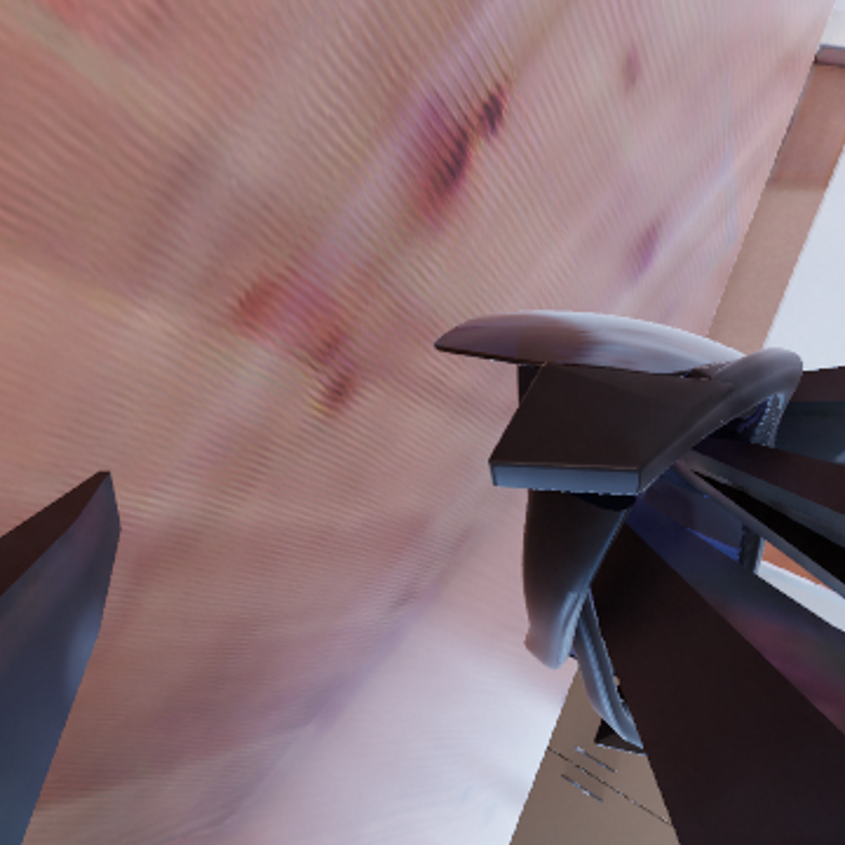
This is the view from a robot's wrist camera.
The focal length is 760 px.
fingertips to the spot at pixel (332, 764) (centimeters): 25.8
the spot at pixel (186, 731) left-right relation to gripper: left
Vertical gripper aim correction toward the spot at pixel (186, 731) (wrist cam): down
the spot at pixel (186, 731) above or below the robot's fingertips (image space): below
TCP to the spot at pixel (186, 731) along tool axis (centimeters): 6.8
